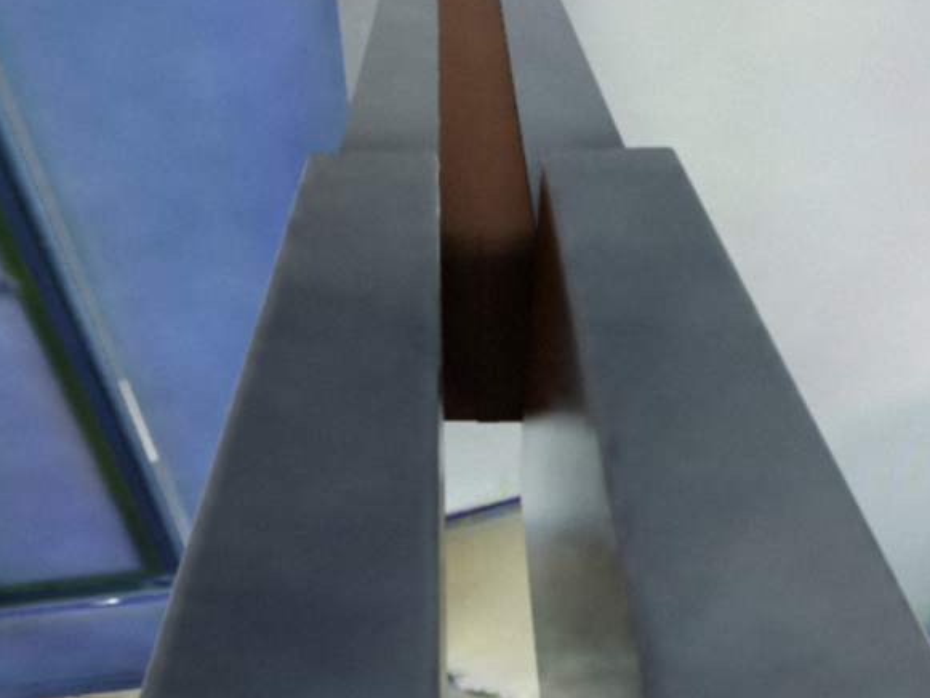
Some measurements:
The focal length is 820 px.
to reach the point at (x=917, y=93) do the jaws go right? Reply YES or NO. YES.
